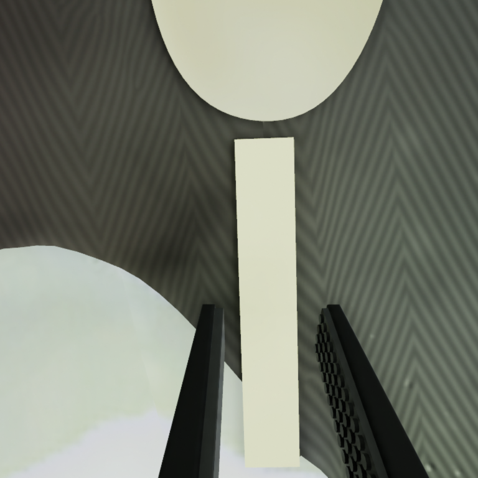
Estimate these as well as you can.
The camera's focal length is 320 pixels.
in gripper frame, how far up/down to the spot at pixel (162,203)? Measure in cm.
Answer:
It's 3.0 centimetres up in the gripper's frame.
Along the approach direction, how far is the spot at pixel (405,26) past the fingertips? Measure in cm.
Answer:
About 7.3 centimetres, forward only.
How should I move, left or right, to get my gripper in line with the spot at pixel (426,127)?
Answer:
That's right.
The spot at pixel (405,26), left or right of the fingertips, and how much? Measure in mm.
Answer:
Just about 57 millimetres right.
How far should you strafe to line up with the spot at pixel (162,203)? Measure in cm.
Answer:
Maybe 4.4 centimetres left.
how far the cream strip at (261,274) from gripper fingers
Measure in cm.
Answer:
2.8 centimetres in a straight line.
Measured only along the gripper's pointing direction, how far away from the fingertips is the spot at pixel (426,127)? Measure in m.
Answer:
0.055 metres from the fingertips.
